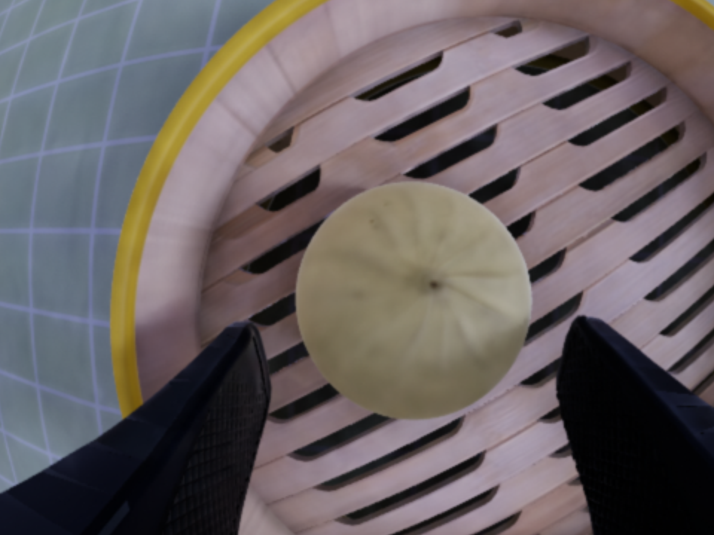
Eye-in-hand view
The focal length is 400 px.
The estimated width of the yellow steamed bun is 0.049 m.
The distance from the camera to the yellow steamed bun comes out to 0.070 m.
